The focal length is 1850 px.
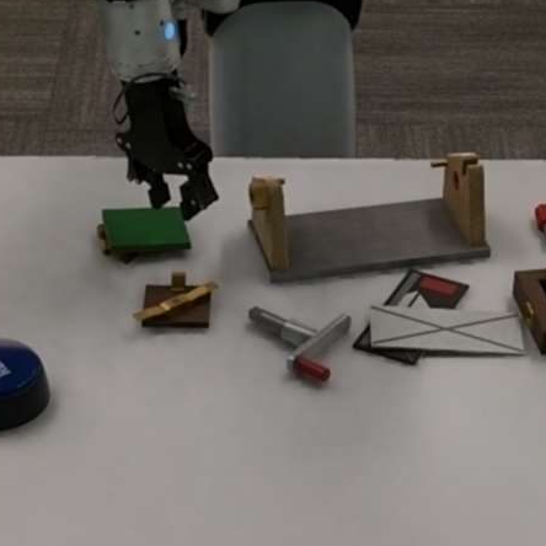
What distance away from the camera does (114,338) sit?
1.53 meters

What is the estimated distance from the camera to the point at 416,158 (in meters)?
3.26

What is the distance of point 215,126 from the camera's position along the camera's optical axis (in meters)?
1.95

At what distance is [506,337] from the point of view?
5.009ft

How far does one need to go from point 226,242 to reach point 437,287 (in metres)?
0.20

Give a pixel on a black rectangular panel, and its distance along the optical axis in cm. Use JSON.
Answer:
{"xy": [421, 284], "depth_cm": 158.9}

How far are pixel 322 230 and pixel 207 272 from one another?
4.52 inches

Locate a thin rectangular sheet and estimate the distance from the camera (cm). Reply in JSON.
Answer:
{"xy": [454, 331], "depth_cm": 152.9}

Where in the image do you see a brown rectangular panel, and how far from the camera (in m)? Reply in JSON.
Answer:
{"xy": [164, 301], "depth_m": 1.542}

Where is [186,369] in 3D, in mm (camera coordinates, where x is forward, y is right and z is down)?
(1492, -70, 78)

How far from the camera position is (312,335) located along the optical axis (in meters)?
1.50

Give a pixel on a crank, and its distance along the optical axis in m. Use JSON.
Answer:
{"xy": [303, 335], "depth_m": 1.506}

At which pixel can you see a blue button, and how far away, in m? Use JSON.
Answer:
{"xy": [0, 390], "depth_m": 1.412}

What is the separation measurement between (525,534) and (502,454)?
9.1cm

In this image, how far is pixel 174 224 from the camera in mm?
1642

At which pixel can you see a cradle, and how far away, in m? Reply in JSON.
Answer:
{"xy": [389, 234], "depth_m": 1.643}

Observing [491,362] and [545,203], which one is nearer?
[491,362]

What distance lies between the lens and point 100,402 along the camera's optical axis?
4.774 ft

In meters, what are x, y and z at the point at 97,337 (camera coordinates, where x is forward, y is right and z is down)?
(1.527, -0.145, 0.053)

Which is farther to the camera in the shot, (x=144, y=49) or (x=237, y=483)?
(x=144, y=49)

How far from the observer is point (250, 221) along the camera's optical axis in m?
1.66

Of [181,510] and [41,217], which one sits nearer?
[181,510]

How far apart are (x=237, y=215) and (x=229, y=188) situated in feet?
0.16
